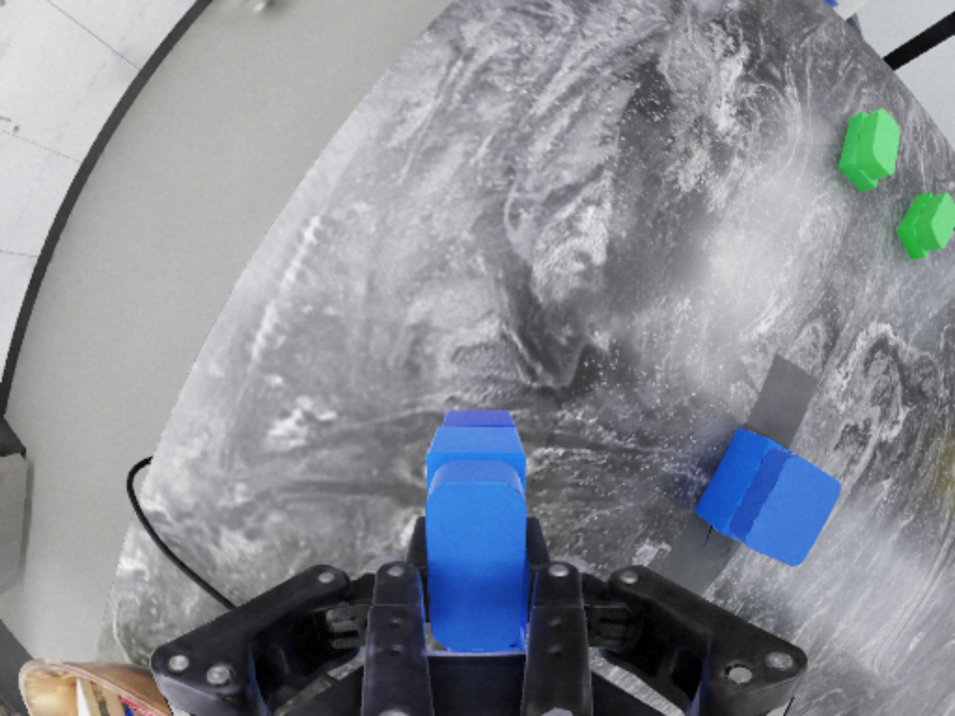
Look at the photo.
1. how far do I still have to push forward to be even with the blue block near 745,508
62mm
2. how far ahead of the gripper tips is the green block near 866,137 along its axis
88mm
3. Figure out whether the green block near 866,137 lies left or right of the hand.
right
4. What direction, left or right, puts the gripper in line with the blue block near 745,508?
right
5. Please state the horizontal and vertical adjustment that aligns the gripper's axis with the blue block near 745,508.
right by 155mm, then down by 25mm
